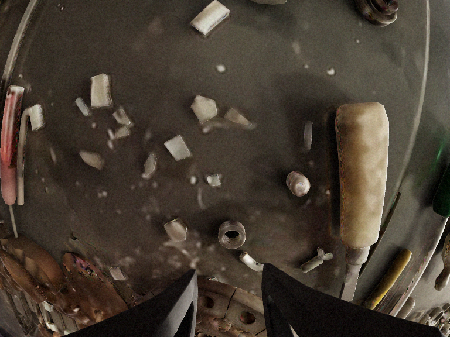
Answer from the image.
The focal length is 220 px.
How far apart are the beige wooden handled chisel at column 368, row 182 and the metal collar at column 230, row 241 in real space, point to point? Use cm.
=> 8.6 centimeters
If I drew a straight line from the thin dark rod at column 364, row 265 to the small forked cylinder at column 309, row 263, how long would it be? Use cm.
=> 5.3 centimeters
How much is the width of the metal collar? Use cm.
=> 1.5 centimeters
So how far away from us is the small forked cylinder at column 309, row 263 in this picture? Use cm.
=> 13.5 centimeters
